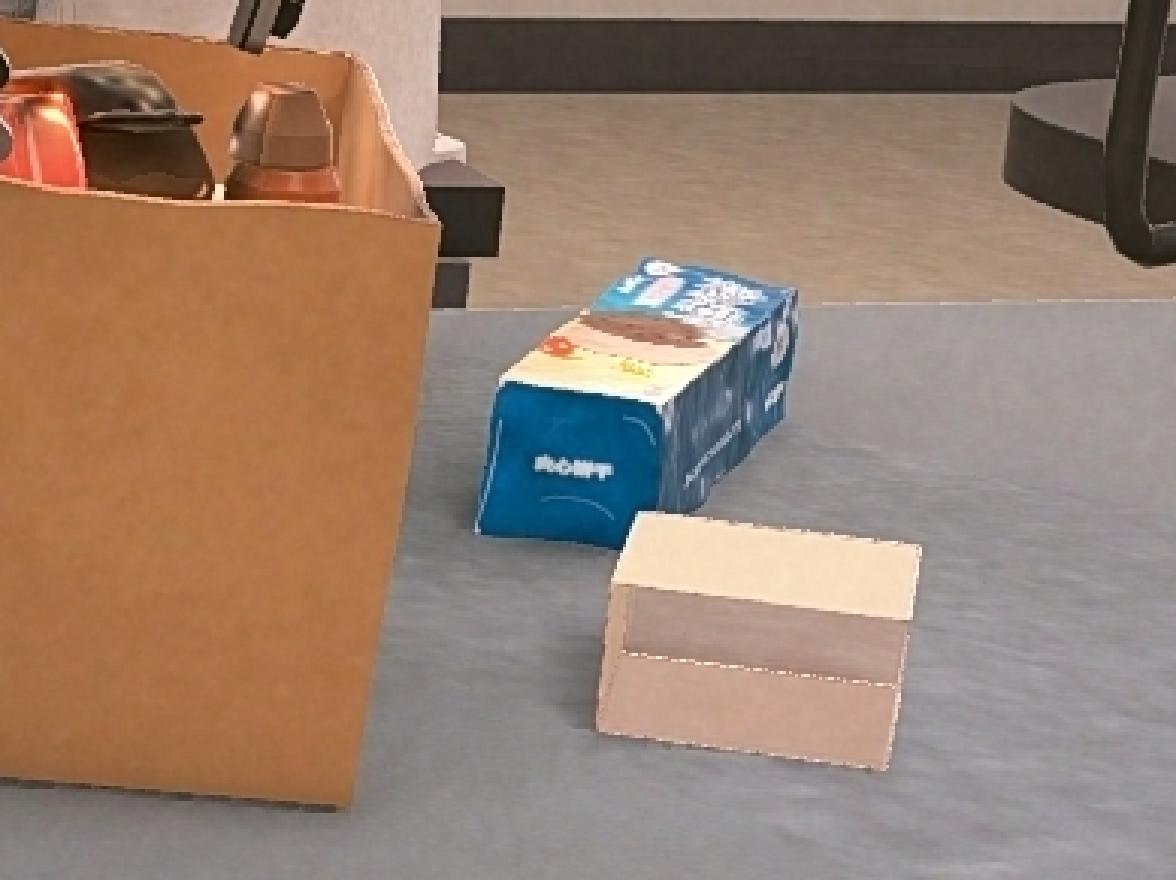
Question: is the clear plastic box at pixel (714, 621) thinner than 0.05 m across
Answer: No.

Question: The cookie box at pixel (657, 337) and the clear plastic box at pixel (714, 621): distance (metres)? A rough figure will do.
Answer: Roughly 0.3 m.

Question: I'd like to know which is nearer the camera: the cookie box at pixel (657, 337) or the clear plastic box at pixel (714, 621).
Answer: The clear plastic box sits closer.

